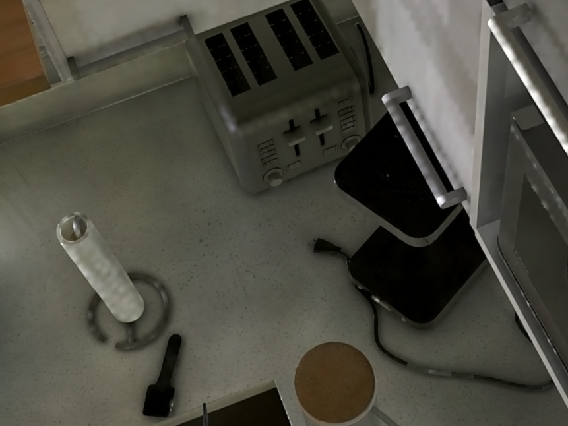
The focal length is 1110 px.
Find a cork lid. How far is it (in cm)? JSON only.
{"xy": [323, 378], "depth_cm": 152.9}
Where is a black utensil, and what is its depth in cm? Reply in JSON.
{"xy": [156, 402], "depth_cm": 178.3}
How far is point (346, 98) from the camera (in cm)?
184.4
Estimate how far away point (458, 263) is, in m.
1.805
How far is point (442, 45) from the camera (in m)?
1.170
